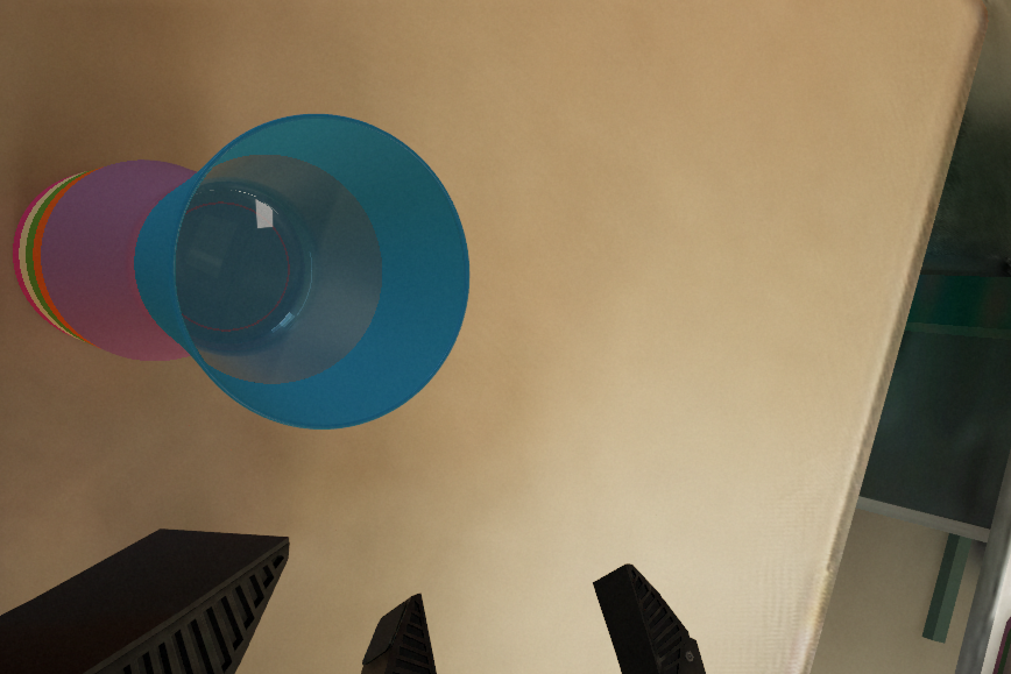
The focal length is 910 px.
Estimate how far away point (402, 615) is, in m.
0.348
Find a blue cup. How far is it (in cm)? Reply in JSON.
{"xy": [372, 270], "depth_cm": 27.3}
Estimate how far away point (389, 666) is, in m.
0.334
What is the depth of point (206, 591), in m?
0.151
